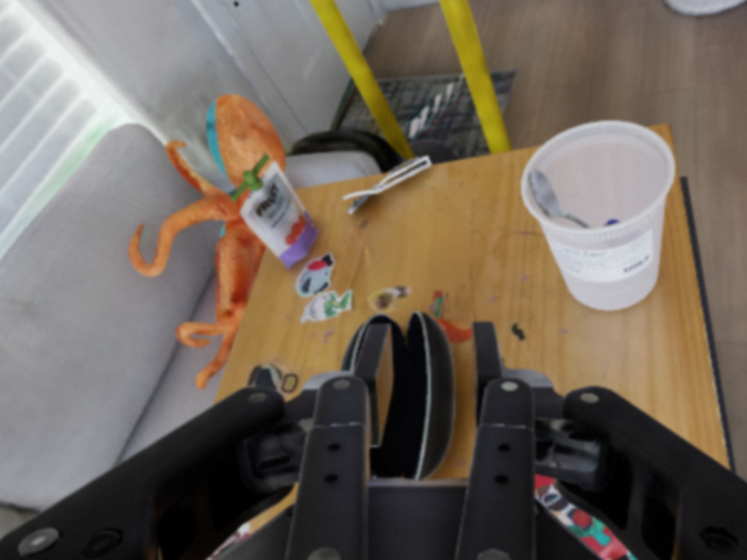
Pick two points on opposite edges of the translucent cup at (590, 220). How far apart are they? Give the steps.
Actual size: about 16.1 cm
Opposite edges: (577, 300), (607, 120)
Apparent size = sqrt((607 - 577)^2 + (300 - 120)^2) = 182 px
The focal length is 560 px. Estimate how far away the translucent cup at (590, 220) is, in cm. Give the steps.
Depth = focal length * actual size / apparent size = 560 * 16.1 / 182 = 49.5 cm
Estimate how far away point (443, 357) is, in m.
0.493
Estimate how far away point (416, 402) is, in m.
0.529
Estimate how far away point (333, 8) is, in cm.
161.8
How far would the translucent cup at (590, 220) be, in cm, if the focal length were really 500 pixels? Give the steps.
Depth = focal length * actual size / apparent size = 500 * 16.1 / 182 = 44.2 cm
